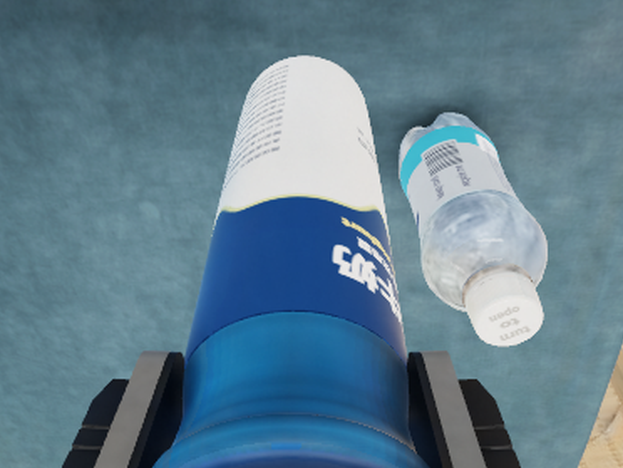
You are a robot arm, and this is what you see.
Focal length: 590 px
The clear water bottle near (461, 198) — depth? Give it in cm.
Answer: 29 centimetres
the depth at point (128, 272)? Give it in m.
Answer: 0.44 metres
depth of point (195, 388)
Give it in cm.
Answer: 10 centimetres
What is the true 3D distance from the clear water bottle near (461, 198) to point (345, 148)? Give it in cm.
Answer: 14 centimetres
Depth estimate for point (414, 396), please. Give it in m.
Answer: 0.11 metres
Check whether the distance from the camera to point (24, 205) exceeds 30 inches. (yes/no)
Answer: no
